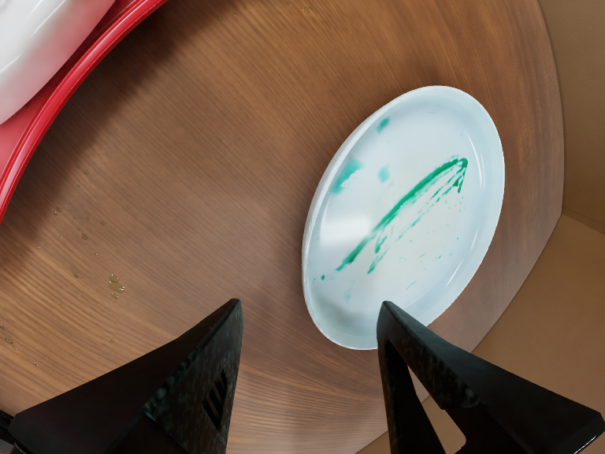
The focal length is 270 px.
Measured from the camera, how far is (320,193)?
111 millimetres

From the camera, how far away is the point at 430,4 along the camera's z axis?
11.7 cm

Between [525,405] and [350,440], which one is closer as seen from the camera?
[525,405]

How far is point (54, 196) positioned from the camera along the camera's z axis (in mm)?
85

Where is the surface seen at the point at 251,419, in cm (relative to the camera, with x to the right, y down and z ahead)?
(-4.8, 18.3, 20.7)

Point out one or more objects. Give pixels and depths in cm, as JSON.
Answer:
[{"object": "pale blue dirty plate", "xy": [426, 171], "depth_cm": 15.7}]

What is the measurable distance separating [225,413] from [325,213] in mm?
103

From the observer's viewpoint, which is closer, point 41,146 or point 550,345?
point 41,146

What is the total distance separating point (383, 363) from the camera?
8.4 cm

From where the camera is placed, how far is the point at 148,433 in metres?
0.03

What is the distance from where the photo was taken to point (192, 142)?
10.6 centimetres

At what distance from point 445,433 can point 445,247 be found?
417 millimetres

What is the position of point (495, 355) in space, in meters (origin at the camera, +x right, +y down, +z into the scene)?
(0.362, 0.241, 0.370)

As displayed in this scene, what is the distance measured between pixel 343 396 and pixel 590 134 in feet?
1.71

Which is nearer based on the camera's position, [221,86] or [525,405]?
[525,405]

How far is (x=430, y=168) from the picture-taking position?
0.518 ft

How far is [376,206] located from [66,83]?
0.16 m

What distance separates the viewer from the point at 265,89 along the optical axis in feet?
0.36
